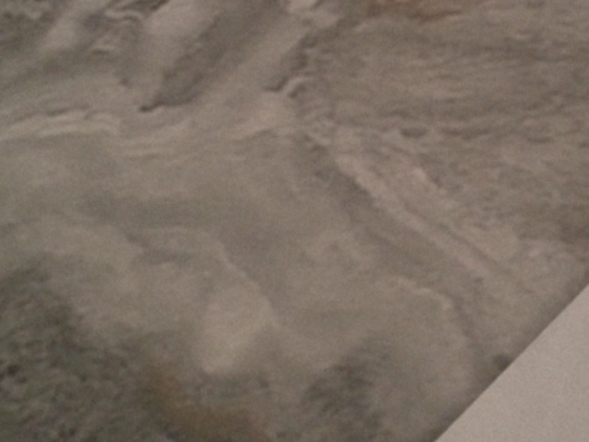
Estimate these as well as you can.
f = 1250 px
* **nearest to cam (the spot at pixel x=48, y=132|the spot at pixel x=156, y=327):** The spot at pixel x=156, y=327.
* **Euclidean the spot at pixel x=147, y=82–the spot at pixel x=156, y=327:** 5.3cm.
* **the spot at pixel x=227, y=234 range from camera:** 20.0cm.
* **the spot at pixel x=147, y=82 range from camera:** 22.4cm.
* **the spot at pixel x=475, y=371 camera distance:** 17.7cm.
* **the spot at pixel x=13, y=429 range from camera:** 18.3cm.
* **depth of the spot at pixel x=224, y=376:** 18.3cm.
